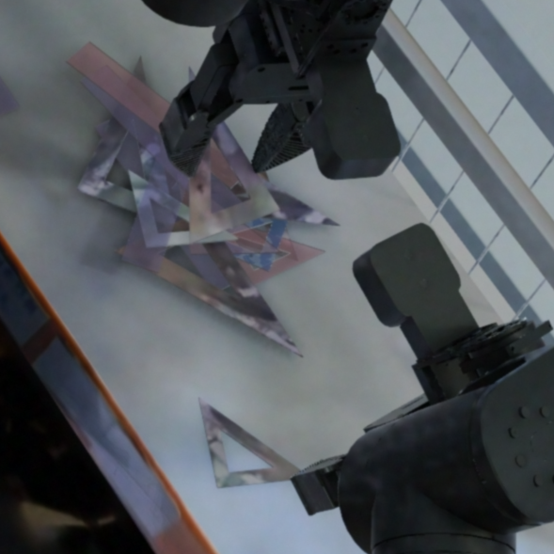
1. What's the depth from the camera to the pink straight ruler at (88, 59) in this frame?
5.2 feet
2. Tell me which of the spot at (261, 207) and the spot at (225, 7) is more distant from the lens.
the spot at (261, 207)
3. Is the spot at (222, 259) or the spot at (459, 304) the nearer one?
the spot at (459, 304)
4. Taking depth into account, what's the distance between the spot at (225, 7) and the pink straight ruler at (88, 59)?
1.1 feet
